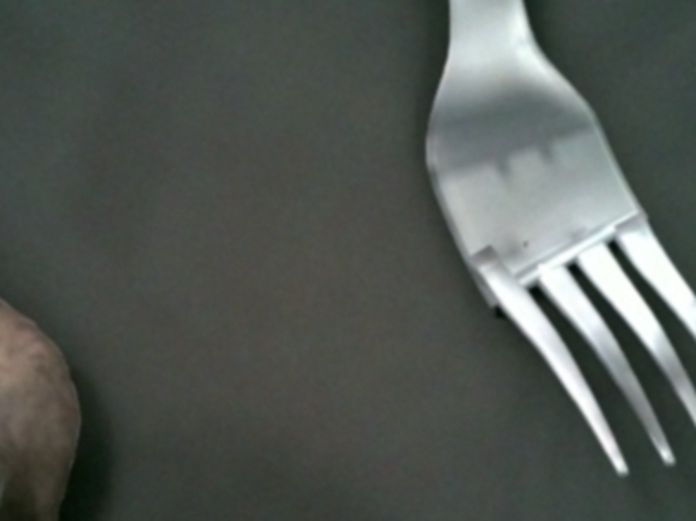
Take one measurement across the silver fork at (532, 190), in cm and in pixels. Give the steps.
Physical size: about 2.3 cm
Edges: (450, 230), (613, 153)
Apparent size = sqrt((613 - 450)^2 + (230 - 153)^2) = 180 px
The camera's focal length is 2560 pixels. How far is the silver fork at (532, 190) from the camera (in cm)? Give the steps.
Distance from the camera = focal length * physical size / apparent size = 2560 * 2.3 / 180 = 32.7 cm
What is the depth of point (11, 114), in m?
0.34
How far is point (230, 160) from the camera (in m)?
0.33
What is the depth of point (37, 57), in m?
0.34
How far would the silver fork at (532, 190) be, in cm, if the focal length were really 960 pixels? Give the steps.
Distance from the camera = focal length * physical size / apparent size = 960 * 2.3 / 180 = 12.3 cm
